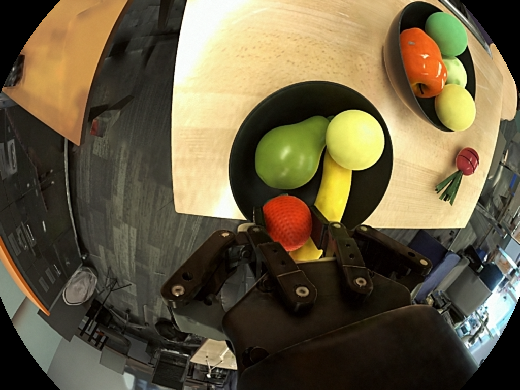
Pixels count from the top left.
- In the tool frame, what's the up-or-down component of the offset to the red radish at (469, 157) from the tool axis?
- Just 7.2 centimetres up.
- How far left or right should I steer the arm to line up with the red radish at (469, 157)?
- 35.3 centimetres right to line up with the red radish at (469, 157).
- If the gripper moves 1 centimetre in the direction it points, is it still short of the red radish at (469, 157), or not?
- Yep.
